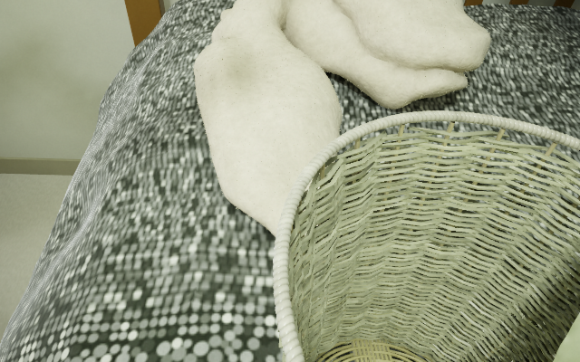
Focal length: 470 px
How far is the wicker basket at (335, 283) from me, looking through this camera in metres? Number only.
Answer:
0.373
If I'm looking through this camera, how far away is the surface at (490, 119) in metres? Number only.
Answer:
0.305
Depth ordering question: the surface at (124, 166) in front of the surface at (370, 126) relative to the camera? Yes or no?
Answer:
no
